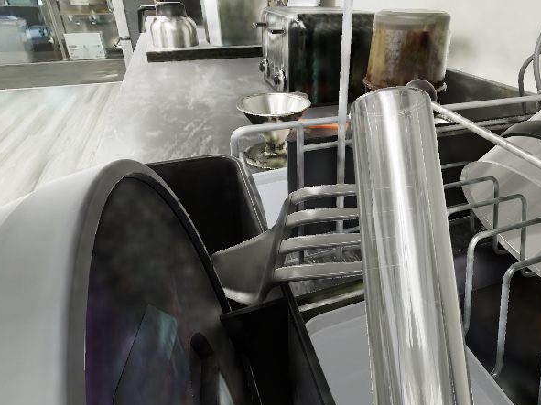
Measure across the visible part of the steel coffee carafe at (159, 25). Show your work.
Real size ≈ 20.8 cm
Edge pixels: (138, 25), (195, 25)
Apparent size = 195 - 138 = 57 px
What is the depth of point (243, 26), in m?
1.23
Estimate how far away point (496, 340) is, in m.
0.24
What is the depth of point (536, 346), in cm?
24.0
